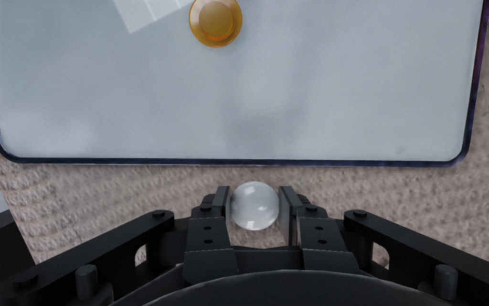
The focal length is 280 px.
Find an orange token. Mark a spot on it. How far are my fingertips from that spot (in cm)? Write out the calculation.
Where the fingertips would meet: pixel (255, 206), depth: about 15.7 cm
Orange token: pixel (219, 27), depth: about 15.7 cm
Ahead = object depth - fingertip depth = 15.7 - 15.7 = 0.0 cm
Right of the fingertips: about -2.0 cm
Down from the fingertips: about -10.0 cm
Distance = sqrt(ahead^2 + right^2 + down^2) = sqrt(0.0^2 + (-2.0)^2 + (-10.0)^2) = 10.2 cm
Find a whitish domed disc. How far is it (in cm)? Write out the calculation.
Position in the image: (254, 210)
Opposite edges: (230, 205), (279, 205)
Apparent size = 279 - 230 = 49 px
Real size: about 2.8 cm
Distance = focal length * real size / apparent size = 280 * 2.8 / 49 = 16.0 cm
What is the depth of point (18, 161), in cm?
17.6
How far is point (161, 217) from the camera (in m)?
0.11
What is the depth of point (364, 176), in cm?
18.5
